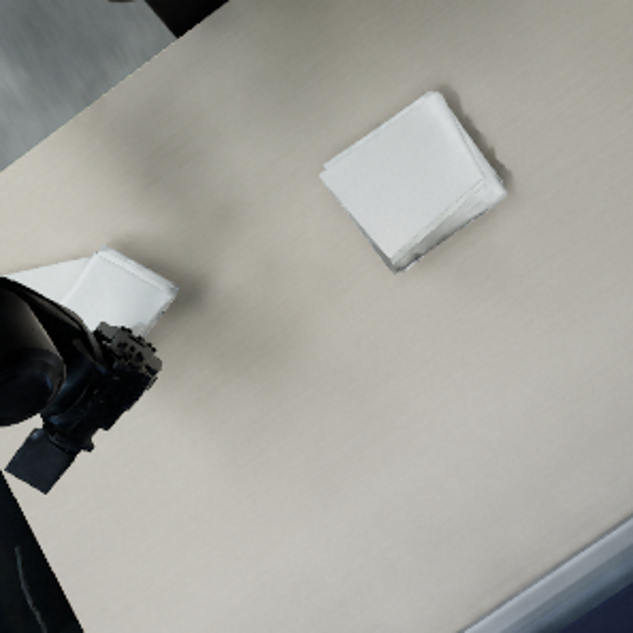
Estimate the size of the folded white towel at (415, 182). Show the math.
Actual size ≈ 18.2 cm
Endpoints: (355, 225), (473, 142)
Size in the image = √((473 - 355)² + (225 - 142)²) = 144 px
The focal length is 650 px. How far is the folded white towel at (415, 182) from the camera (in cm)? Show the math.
Distance = focal length · actual size / size in the image = 650 · 18.2 / 144 = 82.2 cm
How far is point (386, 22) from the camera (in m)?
0.903
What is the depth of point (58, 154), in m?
0.951
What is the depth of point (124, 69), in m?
1.798
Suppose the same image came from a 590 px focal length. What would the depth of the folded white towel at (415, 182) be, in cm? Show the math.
Distance = focal length · actual size / size in the image = 590 · 18.2 / 144 = 74.6 cm
